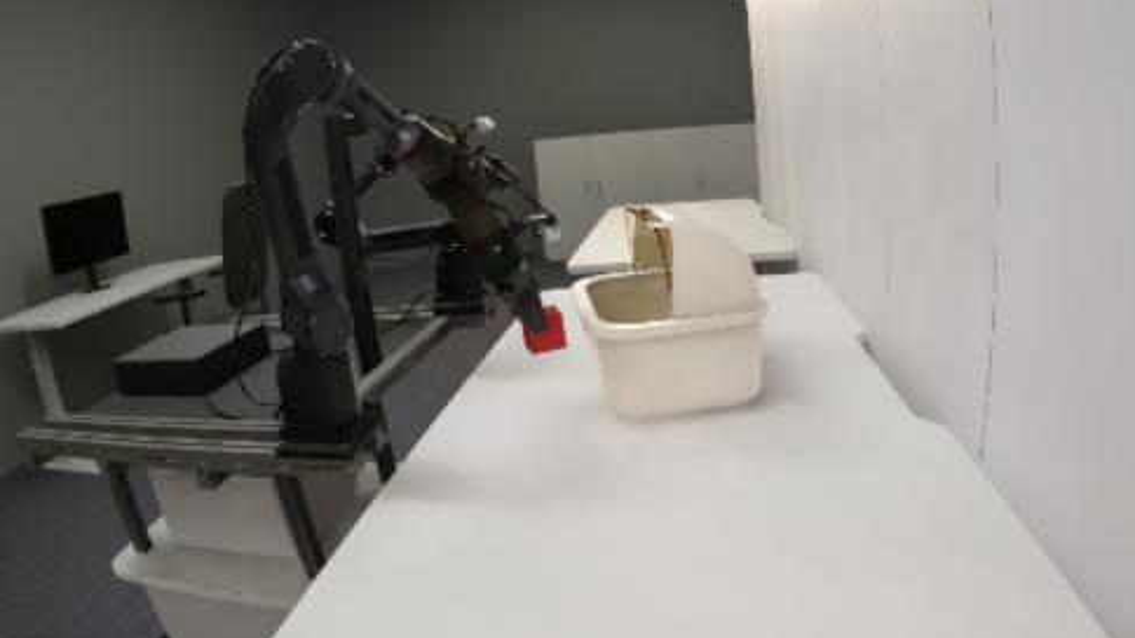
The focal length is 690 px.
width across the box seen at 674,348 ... 10 in
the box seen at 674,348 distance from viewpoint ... 35 in
